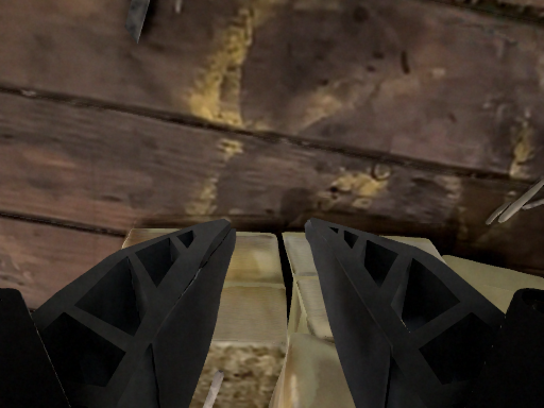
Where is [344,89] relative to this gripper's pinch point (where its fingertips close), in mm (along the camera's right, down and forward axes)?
(45, -79, 92)

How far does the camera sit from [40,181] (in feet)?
0.773

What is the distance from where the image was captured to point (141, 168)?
229 millimetres

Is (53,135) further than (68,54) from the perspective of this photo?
Yes

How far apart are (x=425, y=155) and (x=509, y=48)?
0.073 meters

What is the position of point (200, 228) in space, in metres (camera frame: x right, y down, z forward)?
(-0.021, 0.007, 0.096)

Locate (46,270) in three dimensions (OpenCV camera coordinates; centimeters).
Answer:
(-18.6, 5.5, 27.1)

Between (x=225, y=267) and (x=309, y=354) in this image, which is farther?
(x=309, y=354)

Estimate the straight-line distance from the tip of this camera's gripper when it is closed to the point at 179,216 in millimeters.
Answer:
150

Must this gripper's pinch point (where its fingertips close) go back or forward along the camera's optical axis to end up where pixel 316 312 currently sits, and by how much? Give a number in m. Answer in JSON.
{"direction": "forward", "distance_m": 0.064}

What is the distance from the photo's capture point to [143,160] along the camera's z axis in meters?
0.227

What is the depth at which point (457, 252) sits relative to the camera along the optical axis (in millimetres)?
251

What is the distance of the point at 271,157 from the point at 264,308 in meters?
0.098

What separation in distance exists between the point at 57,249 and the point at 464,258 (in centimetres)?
31.8

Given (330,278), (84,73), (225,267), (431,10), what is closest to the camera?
(330,278)

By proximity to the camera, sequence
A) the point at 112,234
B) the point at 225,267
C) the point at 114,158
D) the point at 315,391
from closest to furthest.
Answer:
the point at 225,267
the point at 315,391
the point at 114,158
the point at 112,234

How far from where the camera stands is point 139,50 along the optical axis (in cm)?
19.6

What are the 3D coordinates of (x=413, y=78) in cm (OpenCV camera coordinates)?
(8.5, -7.6, 19.8)

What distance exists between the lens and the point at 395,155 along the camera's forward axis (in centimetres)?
21.9

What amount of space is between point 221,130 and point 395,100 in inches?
4.39

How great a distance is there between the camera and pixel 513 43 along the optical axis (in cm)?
18.8

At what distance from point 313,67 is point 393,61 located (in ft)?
0.154

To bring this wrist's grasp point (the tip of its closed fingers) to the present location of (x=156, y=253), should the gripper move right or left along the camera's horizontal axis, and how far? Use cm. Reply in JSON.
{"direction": "left", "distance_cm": 2.8}

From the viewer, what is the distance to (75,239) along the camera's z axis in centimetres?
25.7

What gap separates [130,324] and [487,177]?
0.238 m

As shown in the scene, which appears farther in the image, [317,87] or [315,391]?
[317,87]

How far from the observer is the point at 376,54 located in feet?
0.634
